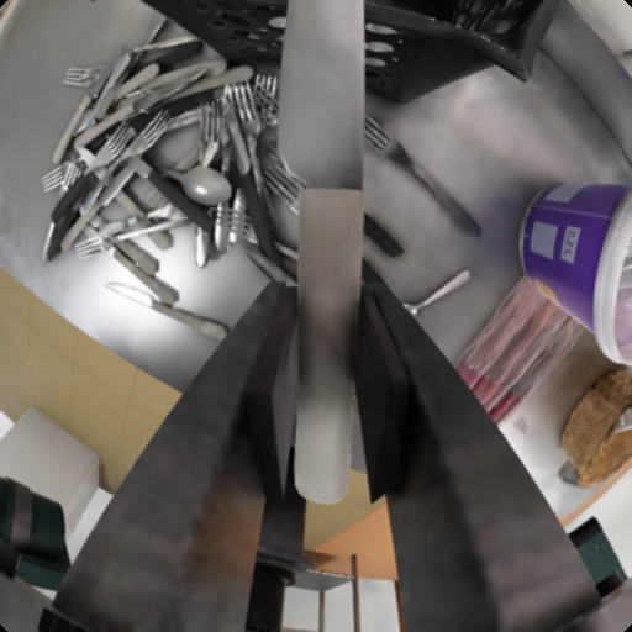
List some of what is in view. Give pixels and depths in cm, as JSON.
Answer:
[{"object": "metal utensil", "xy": [465, 222], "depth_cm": 29.6}, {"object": "beige handled utensil", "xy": [135, 268], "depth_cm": 32.5}, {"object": "beige handled knife", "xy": [328, 317], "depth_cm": 6.6}]

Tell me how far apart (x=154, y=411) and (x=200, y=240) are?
1662 millimetres

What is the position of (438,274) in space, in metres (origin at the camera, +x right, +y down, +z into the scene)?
(0.140, -0.047, 0.326)

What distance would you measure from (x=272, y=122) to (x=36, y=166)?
36.1cm

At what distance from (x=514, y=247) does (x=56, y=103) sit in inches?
25.15

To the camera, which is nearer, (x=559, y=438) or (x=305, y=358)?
(x=305, y=358)

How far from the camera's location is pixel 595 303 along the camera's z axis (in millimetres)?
176

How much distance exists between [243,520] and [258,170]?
0.980ft

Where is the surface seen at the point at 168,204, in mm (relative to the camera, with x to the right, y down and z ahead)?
(-161, -122, 290)

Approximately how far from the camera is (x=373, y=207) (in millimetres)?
300

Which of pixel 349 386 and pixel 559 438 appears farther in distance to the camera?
pixel 559 438

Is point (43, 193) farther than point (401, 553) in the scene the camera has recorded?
Yes

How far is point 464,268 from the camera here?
322mm

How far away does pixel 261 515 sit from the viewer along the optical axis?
0.039m

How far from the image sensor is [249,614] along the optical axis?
0.291m

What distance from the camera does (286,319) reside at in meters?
0.053

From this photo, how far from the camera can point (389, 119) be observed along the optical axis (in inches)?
10.29

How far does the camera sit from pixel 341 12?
3.9 cm
